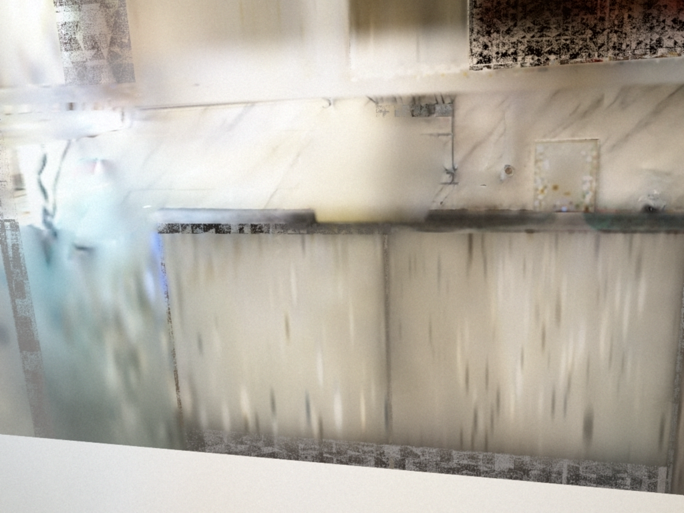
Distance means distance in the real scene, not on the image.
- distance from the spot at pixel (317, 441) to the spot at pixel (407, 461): 1.2 feet
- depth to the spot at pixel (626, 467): 7.7 feet
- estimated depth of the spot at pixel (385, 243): 7.6 feet
